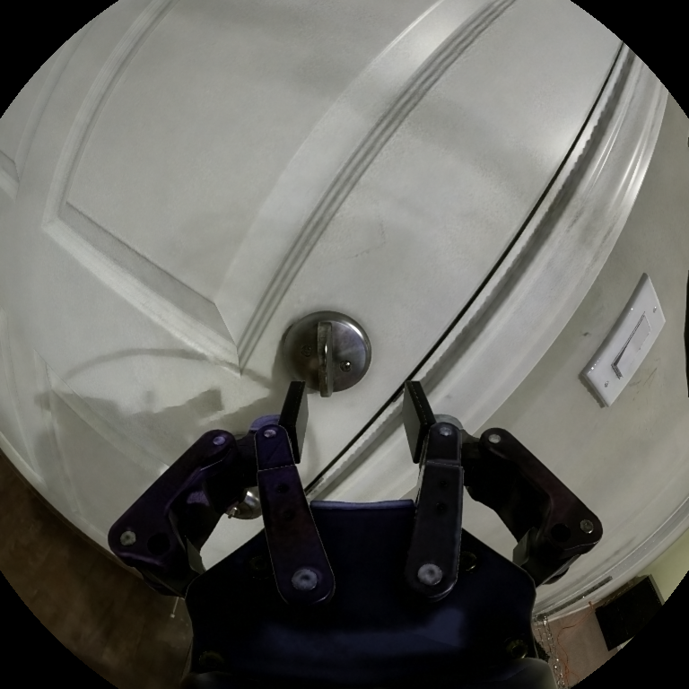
The camera sees the point at [152, 199] at a depth of 162 mm.
The camera is separated from the light switch rocker at [635, 338] by 171 mm.
From the point at [298, 495] to the light switch rocker at [635, 338] it is 317 mm.
